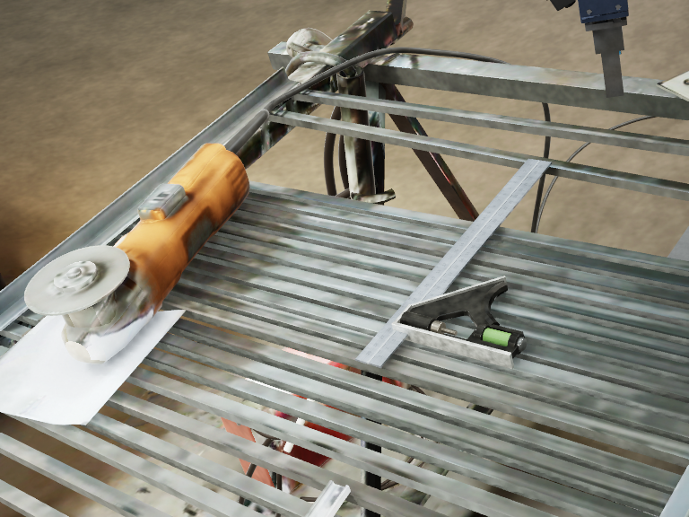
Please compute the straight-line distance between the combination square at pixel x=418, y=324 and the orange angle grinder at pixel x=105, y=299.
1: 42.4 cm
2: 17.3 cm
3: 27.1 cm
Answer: 3
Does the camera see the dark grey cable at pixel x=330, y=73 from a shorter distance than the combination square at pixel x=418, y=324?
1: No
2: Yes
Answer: 1
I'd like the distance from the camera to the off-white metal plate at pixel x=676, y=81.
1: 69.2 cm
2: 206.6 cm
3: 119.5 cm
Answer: 3
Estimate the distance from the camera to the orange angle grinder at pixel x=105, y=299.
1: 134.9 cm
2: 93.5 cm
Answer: 2
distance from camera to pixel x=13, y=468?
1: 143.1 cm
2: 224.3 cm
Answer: 2
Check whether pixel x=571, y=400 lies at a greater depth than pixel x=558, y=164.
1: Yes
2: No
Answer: 2
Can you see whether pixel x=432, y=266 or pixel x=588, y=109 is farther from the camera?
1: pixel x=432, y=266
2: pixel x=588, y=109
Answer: 2
